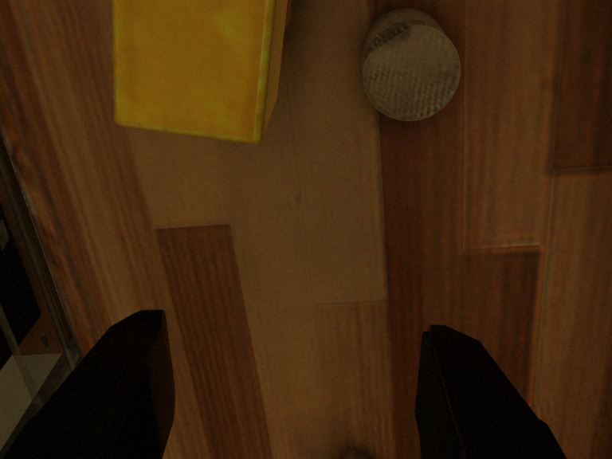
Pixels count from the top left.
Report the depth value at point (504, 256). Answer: Point (504, 256) appears at a camera distance of 23.9 centimeters.
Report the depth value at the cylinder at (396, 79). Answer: The cylinder at (396, 79) appears at a camera distance of 18.0 centimeters.
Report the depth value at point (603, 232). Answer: Point (603, 232) appears at a camera distance of 23.2 centimeters.
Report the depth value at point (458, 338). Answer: Point (458, 338) appears at a camera distance of 11.9 centimeters.
